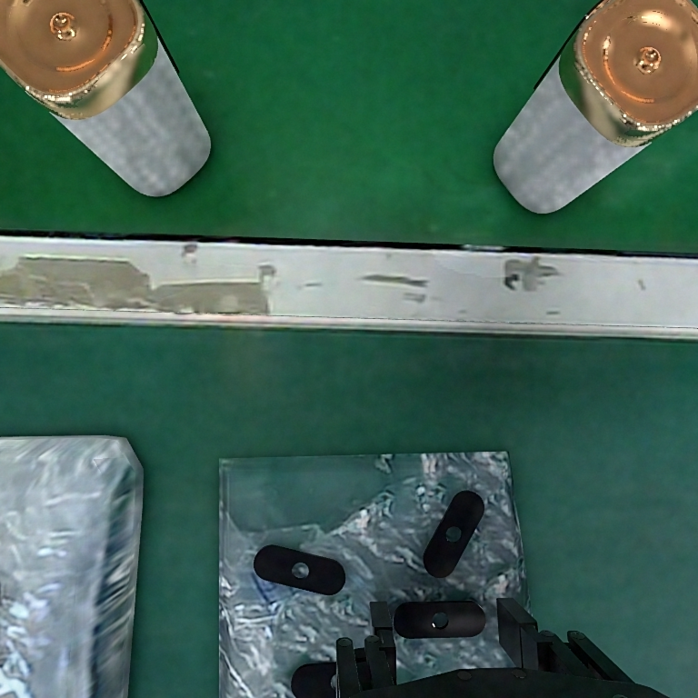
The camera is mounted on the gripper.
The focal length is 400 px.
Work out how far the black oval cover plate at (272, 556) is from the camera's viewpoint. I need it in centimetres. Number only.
18.0

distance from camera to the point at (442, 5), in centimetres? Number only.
21.6

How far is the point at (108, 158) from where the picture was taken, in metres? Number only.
0.166

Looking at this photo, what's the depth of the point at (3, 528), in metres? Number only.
0.152

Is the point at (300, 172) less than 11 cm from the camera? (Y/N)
N

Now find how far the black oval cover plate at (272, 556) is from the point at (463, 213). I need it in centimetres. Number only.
19.3

